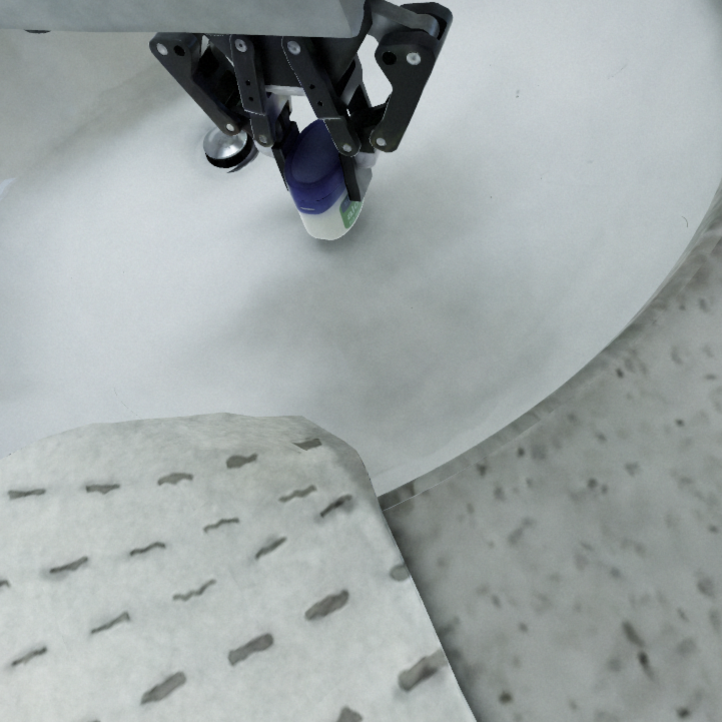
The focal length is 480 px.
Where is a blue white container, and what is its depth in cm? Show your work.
Position in the image: (315, 182)
Endpoints: (296, 139), (344, 234)
Apparent size = sqrt((344 - 296)**2 + (234 - 139)**2) = 106 px
Physical size ~ 6.0 cm
Distance from the camera = focal length * physical size / apparent size = 480 * 6.0 / 106 = 27.2 cm
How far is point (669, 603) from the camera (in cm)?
10.7
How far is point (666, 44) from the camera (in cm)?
23.6
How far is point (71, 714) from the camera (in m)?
0.111
